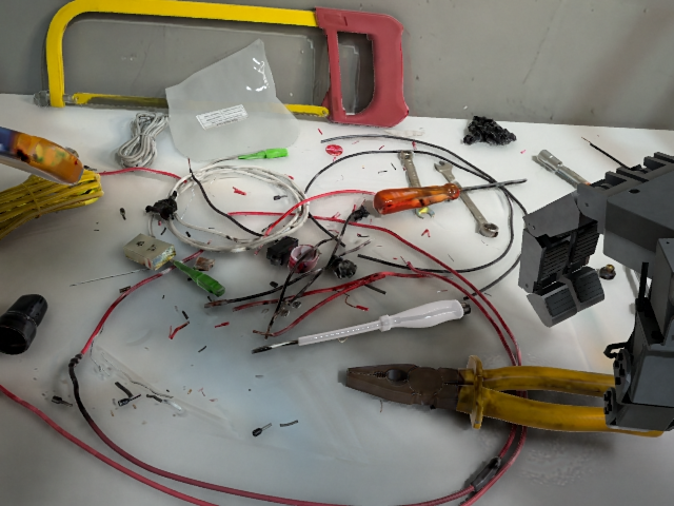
Could you estimate how far the steel wrench at pixel (484, 231) is from the camera in inches? Number only.
22.6
Under 60 inches from the camera, the translucent plastic bag at pixel (203, 130)?
yes
So how far is the surface at (655, 98) from the black block at pixel (288, 246) in inches? Number only.
23.1
Hey, which is nearer the camera, the utility knife at pixel (40, 157) or the yellow handled pliers at pixel (480, 396)?
utility knife
Determine whether the white fibre cable coil at pixel (223, 249) is located at a distance greater than 9 inches from the camera.
yes
Compute the depth of the black block at pixel (288, 246) in camera coordinates. Give it in inches. Number only.
20.3
In this picture, how far from the camera is the surface at (265, 458) in inches? Number only.
14.8
Please report the distance between the lens and the surface at (202, 468). Give it in inches. Number only.
14.4
